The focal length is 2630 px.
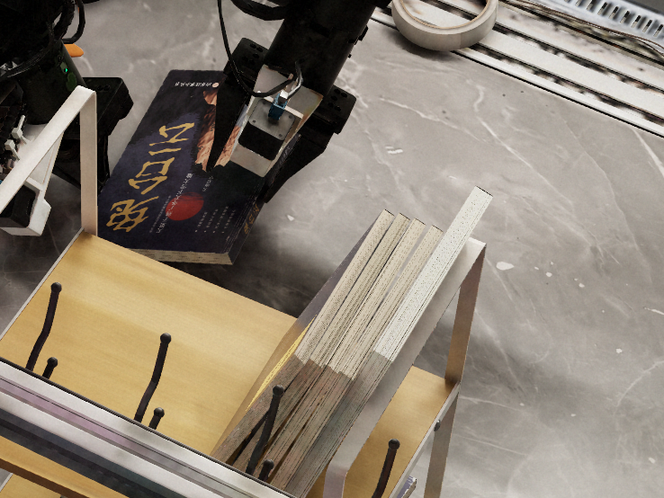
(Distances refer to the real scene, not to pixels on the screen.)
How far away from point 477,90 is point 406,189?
12.9 cm

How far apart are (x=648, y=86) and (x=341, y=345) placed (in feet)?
2.479

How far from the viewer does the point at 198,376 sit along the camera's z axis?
1.774 meters

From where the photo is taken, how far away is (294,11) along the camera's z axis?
2.007m

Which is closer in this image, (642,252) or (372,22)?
(642,252)

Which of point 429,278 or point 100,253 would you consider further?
point 100,253

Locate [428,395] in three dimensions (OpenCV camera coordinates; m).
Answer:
(0.065, 0.099, 1.769)

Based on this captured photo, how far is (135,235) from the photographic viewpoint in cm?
208.2

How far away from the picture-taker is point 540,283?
210.5 centimetres

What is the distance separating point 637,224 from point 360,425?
638 millimetres

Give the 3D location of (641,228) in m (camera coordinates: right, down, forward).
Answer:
(0.253, -0.017, 2.144)

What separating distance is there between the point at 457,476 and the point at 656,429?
16.1cm

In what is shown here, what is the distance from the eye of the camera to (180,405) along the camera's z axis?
1758 mm

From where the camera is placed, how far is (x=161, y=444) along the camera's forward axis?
150.2 centimetres

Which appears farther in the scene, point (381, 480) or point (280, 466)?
point (280, 466)

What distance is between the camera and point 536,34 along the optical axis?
7.475ft

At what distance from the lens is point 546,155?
219.2cm
